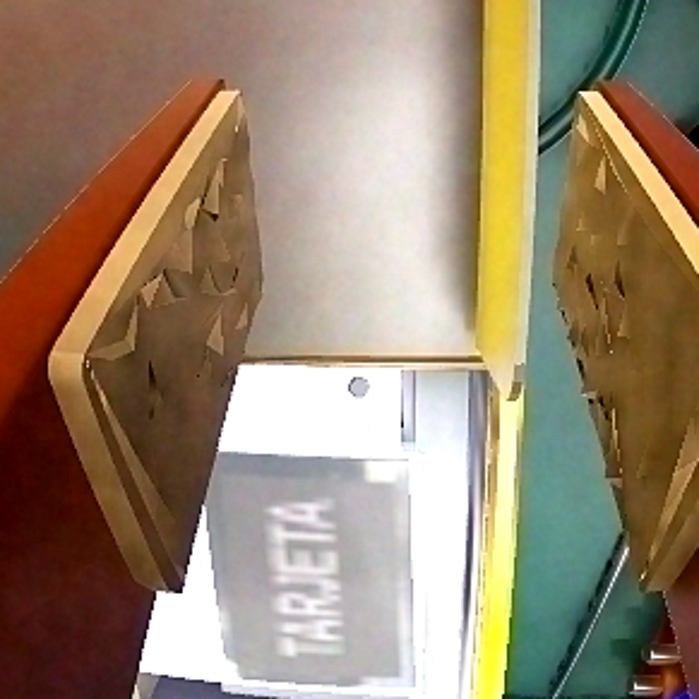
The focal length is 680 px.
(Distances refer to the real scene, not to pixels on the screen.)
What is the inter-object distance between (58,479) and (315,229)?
0.450ft

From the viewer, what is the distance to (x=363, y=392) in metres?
0.22

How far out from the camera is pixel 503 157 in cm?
11.9

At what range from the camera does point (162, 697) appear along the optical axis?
0.842ft

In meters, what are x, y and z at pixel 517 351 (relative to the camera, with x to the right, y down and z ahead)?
(0.027, 0.001, 0.109)

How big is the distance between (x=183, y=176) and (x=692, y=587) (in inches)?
1.73

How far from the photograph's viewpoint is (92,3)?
0.14m

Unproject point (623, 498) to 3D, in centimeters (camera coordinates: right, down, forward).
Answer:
(2.0, 1.2, 4.7)

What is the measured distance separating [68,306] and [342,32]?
132 mm

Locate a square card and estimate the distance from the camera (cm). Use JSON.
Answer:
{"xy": [284, 508], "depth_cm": 20.7}

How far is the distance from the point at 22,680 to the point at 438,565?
199 mm

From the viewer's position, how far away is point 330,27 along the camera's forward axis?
144mm

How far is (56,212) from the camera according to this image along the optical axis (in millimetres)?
169

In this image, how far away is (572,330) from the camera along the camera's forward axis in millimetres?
61

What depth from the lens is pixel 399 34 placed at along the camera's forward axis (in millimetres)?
143
